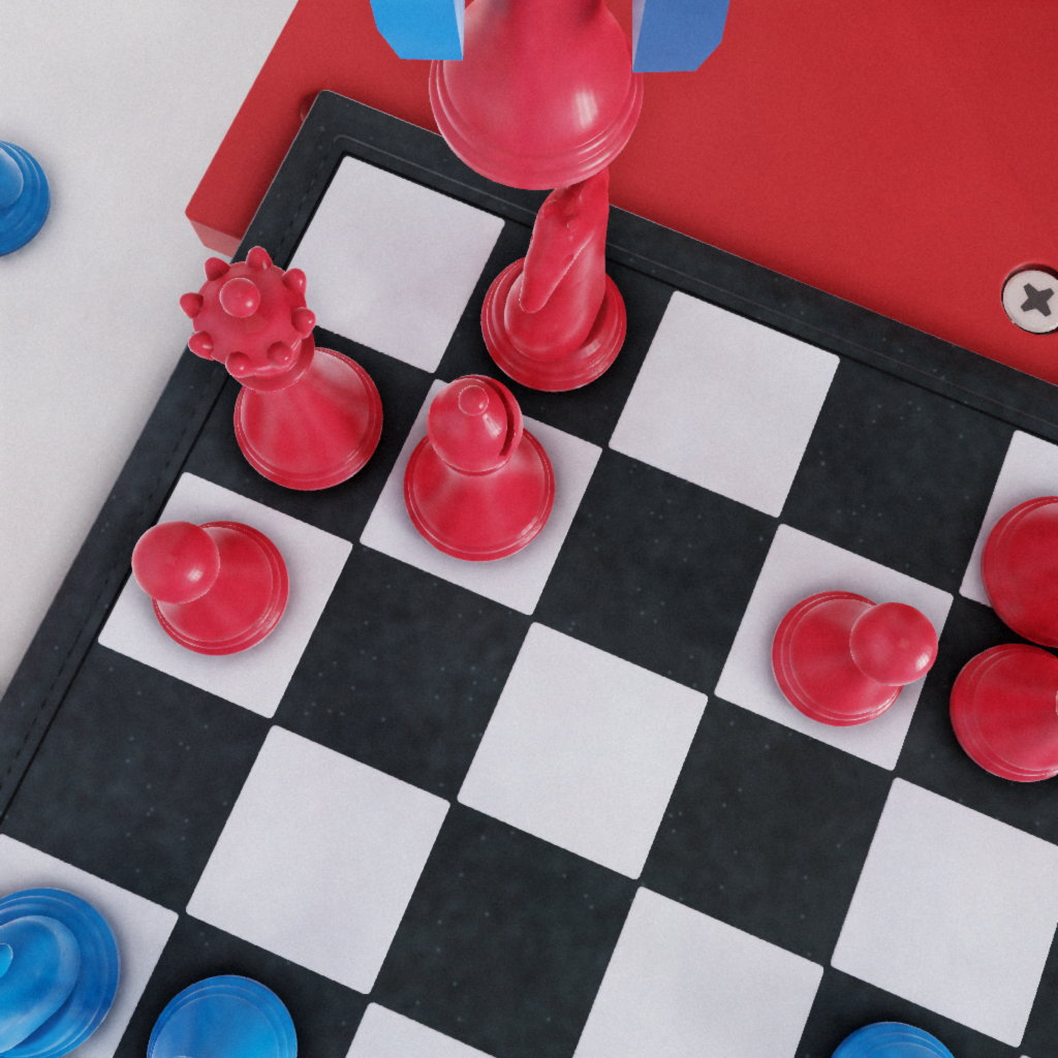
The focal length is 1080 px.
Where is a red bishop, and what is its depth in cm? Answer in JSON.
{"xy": [455, 501], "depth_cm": 11.3}
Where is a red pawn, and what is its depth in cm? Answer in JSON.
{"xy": [870, 654], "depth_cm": 10.1}
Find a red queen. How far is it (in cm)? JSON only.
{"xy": [334, 403], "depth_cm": 11.4}
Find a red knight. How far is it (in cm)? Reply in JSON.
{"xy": [564, 303], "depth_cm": 11.1}
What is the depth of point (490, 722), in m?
0.119
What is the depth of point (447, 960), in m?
0.114
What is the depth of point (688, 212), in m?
0.140
